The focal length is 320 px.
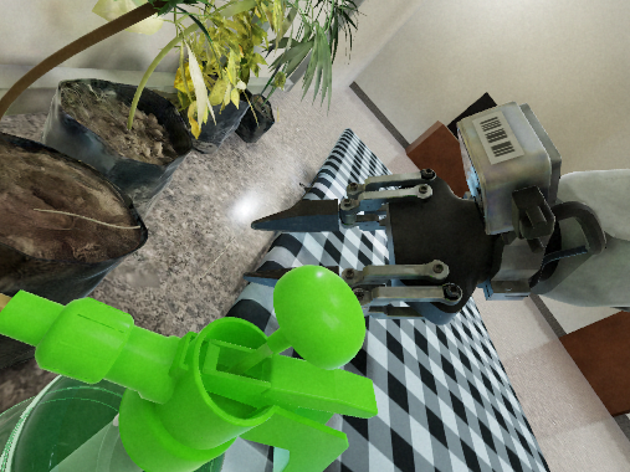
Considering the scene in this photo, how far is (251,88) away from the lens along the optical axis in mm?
1016

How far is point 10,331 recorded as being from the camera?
0.258 feet

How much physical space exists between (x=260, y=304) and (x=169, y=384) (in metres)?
0.325

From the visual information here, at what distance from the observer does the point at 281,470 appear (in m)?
0.145

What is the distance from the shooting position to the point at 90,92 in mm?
332

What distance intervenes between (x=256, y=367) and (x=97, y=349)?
5.0 cm

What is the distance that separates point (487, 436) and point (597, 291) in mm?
672

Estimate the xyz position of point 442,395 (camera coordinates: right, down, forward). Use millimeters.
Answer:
(250, 313, 630)

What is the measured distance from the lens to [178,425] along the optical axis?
0.095 metres

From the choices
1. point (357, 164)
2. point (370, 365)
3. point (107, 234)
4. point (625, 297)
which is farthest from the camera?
point (357, 164)

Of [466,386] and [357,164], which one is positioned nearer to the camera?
[466,386]

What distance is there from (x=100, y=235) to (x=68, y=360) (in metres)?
0.197

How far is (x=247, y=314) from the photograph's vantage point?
1.280 ft

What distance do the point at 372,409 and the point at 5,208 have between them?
0.256 m

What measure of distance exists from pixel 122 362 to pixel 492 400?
957mm

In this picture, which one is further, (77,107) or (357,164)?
(357,164)

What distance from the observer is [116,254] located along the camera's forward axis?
0.803 ft

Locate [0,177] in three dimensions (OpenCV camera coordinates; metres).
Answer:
(-0.218, -0.041, 0.213)

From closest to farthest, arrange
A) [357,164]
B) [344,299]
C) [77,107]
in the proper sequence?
1. [344,299]
2. [77,107]
3. [357,164]

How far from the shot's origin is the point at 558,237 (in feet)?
0.542

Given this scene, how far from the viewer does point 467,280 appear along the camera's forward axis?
6.67 inches

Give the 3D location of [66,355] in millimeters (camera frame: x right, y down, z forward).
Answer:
(-65, 31, 81)

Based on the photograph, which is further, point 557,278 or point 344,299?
point 557,278
